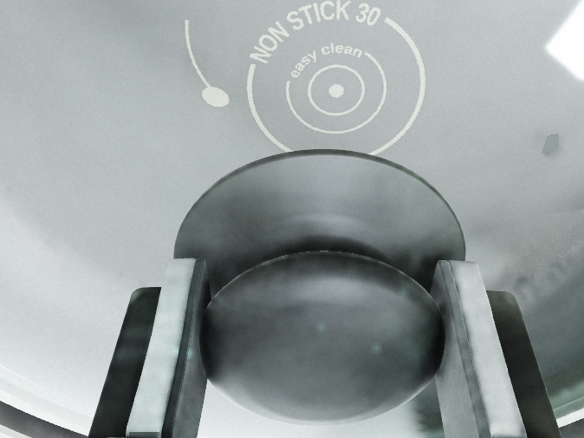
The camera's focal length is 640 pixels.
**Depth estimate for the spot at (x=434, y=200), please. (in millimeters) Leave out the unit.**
119

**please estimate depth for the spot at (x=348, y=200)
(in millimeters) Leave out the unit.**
116

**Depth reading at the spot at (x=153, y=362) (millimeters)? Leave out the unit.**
102

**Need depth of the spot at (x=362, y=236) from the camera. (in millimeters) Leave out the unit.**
118

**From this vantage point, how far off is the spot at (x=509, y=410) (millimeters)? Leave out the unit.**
94

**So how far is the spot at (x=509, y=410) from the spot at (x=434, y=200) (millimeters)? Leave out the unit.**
41

